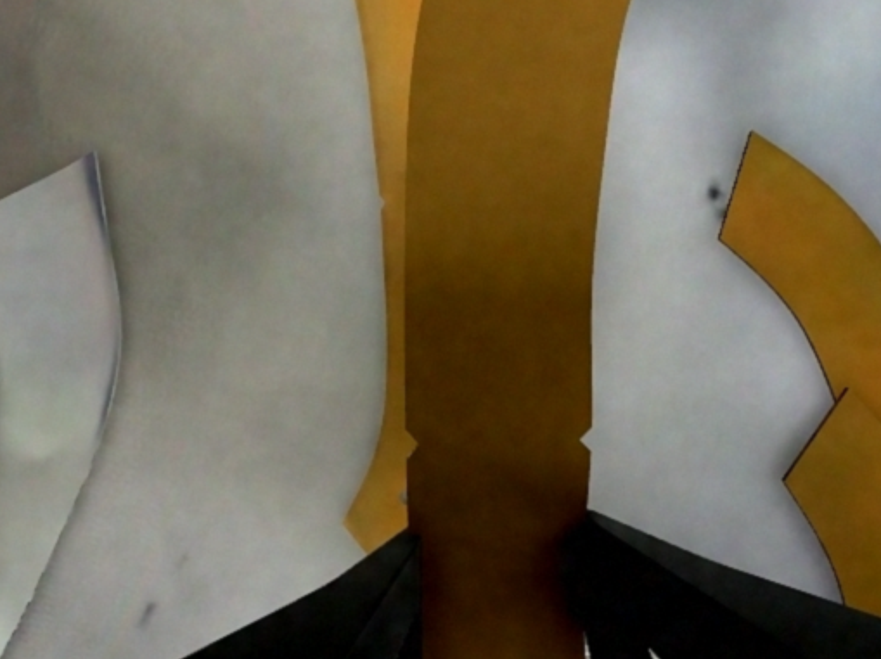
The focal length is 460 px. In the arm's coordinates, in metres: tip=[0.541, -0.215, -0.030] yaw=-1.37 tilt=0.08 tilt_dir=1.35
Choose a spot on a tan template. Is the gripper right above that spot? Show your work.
Tan template: pixel (840, 265)
Going straight down, the gripper lands at: (502, 448)
Error right in the picture ≈ 0.086 m
Error up in the picture ≈ 0.053 m
Picture right, in the arm's axes = (cos(yaw), sin(yaw)) = (cos(-1.37), sin(-1.37)) = (0.199, -0.980)
Picture up, in the arm's axes = (-sin(yaw), cos(yaw)) = (0.980, 0.199)
Move = error right × picture right + error up × picture up = 0.086 × (0.199, -0.980) + 0.053 × (0.980, 0.199) = (0.069, -0.074) m
New position = tip + move = (0.541, -0.215) + (0.069, -0.074) = (0.610, -0.289) m
Length of the move = √(0.069² + (-0.074)²) = 0.101 m
Lined up (within 0.02 m)? 0.101 ≥ 0.02, so no
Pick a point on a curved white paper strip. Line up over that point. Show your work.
Curved white paper strip: pixel (30, 481)
Going straight down, the gripper lands at: (502, 448)
Error right in the picture ≈ -0.145 m
Error up in the picture ≈ -0.013 m
Picture right, in the arm's axes = (cos(yaw), sin(yaw)) = (cos(-1.37), sin(-1.37)) = (0.199, -0.980)
Picture up, in the arm's axes = (-sin(yaw), cos(yaw)) = (0.980, 0.199)
Move = error right × picture right + error up × picture up = -0.145 × (0.199, -0.980) + (-0.013) × (0.980, 0.199) = (-0.042, 0.140) m
New position = tip + move = (0.541, -0.215) + (-0.042, 0.140) = (0.499, -0.075) m
Length of the move = √((-0.042)² + 0.140²) = 0.146 m
Lined up before moving (within 0.02 m)? 0.146 ≥ 0.02, so no
